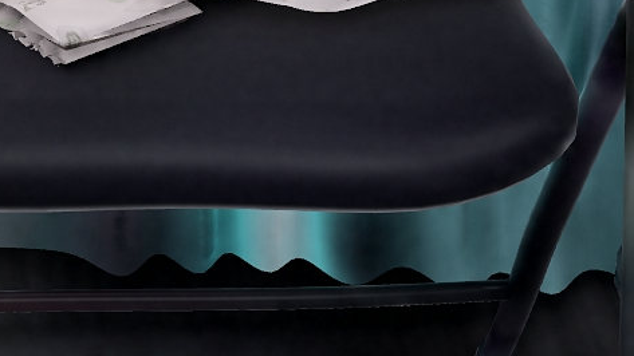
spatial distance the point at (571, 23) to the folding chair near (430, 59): 1.3 feet
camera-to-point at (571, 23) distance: 5.0 feet
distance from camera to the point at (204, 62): 3.8 feet
